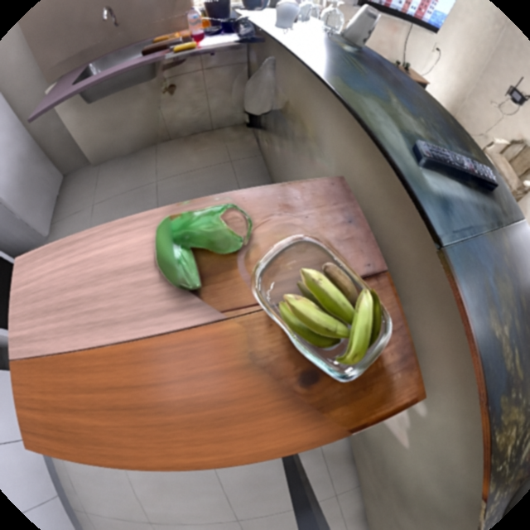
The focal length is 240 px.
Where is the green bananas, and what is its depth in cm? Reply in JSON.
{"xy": [315, 326], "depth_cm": 36.8}
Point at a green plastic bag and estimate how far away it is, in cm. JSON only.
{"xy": [185, 274], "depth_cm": 44.5}
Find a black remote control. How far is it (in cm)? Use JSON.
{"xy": [445, 161], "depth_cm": 27.9}
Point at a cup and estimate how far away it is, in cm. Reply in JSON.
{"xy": [286, 8], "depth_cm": 42.1}
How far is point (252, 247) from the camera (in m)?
0.502
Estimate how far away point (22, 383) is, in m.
0.349
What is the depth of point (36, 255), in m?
0.486
